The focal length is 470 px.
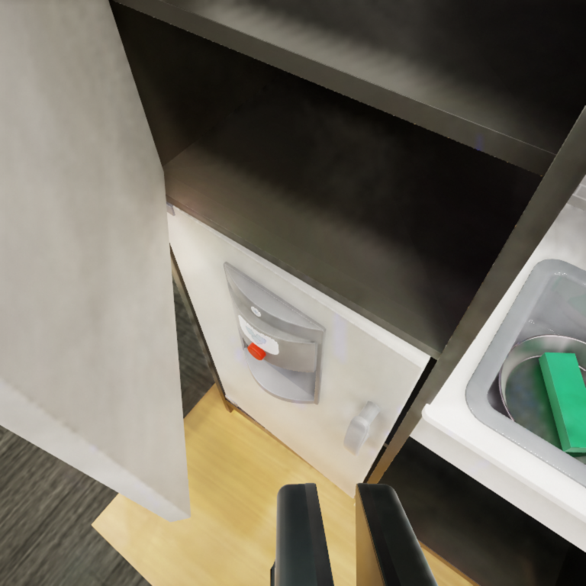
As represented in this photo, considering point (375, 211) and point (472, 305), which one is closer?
point (472, 305)

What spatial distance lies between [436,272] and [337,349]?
0.101m

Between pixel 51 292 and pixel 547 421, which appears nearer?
pixel 51 292

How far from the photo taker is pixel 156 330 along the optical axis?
0.252 m

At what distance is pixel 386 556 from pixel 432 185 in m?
0.375

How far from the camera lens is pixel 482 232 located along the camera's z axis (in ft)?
1.202

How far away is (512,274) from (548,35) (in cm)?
12.6

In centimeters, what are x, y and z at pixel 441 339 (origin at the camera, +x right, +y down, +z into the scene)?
(10.0, 3.2, 31.5)

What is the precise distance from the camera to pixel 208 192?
0.394m

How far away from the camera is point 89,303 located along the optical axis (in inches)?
6.07

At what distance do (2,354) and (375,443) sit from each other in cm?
43.9

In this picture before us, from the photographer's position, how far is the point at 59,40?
0.565ft

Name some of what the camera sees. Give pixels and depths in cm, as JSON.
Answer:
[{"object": "fridge door", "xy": [292, 362], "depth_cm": 42.3}]

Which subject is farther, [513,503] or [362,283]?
[513,503]

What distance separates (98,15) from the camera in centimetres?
24.9

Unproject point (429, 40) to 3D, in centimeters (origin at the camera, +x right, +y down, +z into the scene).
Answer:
(6.9, -12.8, 23.6)

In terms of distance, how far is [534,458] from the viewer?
0.346 m

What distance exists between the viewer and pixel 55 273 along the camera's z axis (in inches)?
5.13
